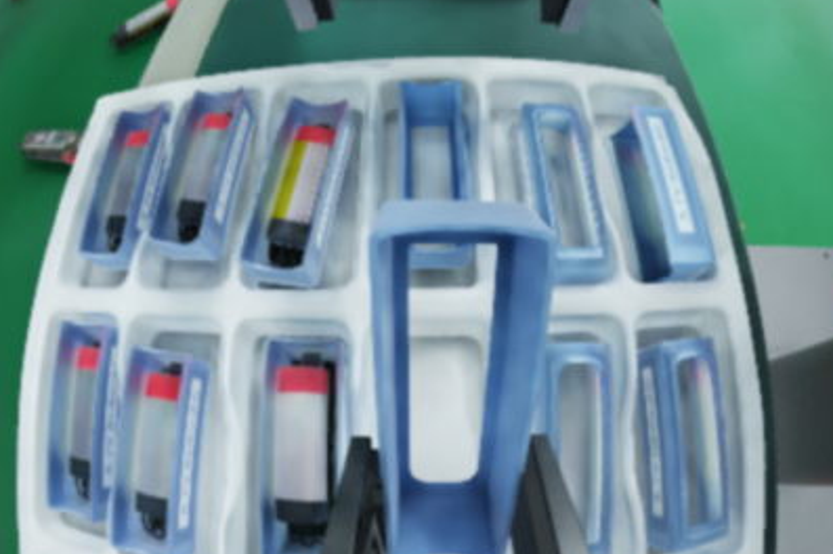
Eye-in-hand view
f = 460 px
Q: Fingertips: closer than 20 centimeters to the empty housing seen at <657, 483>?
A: Yes
